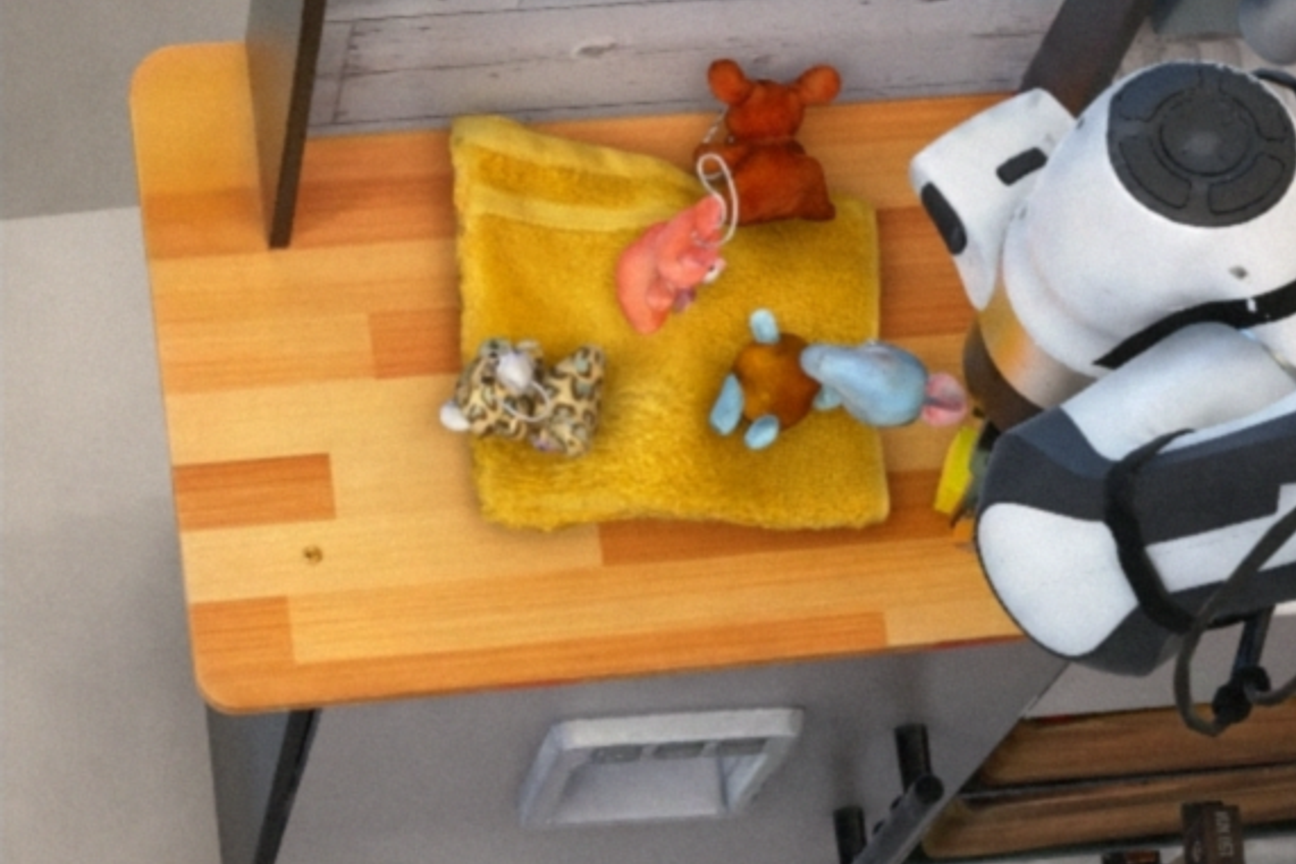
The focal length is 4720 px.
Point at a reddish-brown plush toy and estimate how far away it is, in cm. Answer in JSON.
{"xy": [766, 109], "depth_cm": 202.2}
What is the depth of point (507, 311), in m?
2.003
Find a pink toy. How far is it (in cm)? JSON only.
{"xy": [650, 282], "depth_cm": 198.5}
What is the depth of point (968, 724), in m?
2.171
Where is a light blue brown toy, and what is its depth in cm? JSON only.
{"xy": [854, 375], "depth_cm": 196.1}
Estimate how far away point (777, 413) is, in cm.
198.0
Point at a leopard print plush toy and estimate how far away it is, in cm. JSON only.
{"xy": [482, 397], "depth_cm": 196.0}
